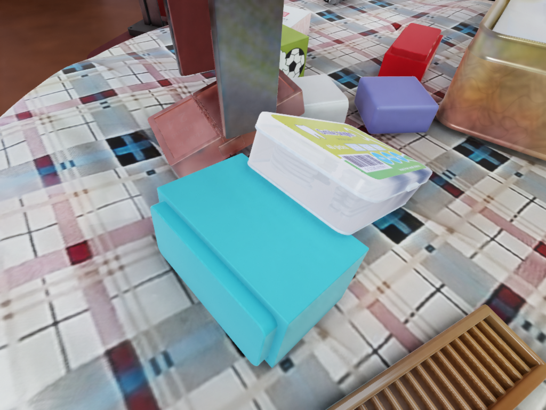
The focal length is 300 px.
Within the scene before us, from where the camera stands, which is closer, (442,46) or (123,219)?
(123,219)

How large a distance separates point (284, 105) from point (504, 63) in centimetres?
12.0

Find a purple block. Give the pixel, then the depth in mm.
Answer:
(407, 102), 182 mm

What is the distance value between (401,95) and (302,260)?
0.147m

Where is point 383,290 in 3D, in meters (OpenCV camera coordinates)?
(0.045, 0.035, 0.123)

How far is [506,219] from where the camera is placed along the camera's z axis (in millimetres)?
150

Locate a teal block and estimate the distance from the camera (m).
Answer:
(289, 271), 0.086 m

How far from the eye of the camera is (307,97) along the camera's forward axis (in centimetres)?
17.7

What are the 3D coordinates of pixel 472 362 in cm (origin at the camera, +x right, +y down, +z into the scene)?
(6.4, 5.0, 9.7)

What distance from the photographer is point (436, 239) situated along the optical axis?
141 mm

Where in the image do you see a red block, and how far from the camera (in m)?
(425, 40), 0.234 m

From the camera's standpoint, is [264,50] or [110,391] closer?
[110,391]

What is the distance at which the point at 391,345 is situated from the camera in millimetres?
108

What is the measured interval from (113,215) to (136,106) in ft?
0.286

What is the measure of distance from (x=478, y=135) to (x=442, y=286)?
0.116 m

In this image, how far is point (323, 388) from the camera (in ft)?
0.315

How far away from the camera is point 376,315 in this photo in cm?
11.6

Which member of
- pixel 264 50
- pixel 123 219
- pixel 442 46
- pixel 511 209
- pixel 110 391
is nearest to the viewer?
pixel 110 391

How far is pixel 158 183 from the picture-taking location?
152 millimetres

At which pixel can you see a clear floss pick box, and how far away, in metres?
(358, 186), 0.088 metres

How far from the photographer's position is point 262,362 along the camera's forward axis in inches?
3.90
